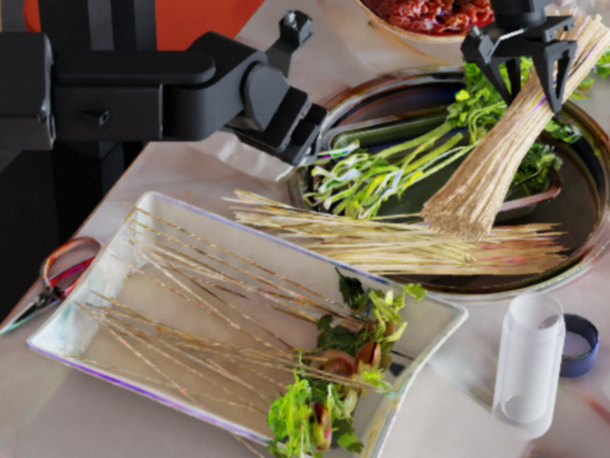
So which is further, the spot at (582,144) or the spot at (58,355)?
The spot at (582,144) lies farther out.

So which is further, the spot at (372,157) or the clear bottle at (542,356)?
The spot at (372,157) lies farther out.

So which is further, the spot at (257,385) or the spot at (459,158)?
The spot at (459,158) lies farther out.

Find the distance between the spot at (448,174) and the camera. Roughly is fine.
It's roughly 8 feet from the lens.

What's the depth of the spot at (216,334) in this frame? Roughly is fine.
The spot at (216,334) sits about 7 feet away.

